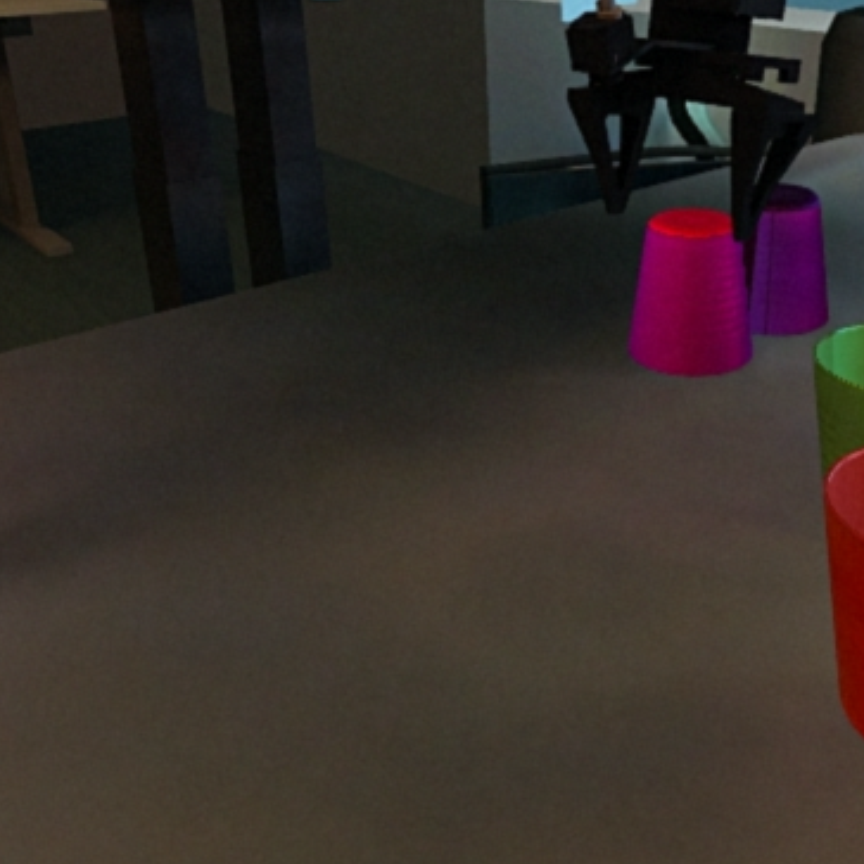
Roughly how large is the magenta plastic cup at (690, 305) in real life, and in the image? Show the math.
Physical span: about 9.9 cm
Endpoints: (690, 209), (690, 376)
Apparent span = 376 - 209 = 167 px
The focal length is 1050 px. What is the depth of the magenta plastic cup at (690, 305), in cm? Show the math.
Depth = focal length * physical span / apparent span = 1050 * 9.9 / 167 = 62.2 cm
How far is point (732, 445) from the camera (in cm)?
52.5
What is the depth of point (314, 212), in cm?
94.1
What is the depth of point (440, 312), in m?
0.700
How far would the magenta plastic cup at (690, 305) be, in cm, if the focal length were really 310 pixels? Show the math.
Depth = focal length * physical span / apparent span = 310 * 9.9 / 167 = 18.4 cm
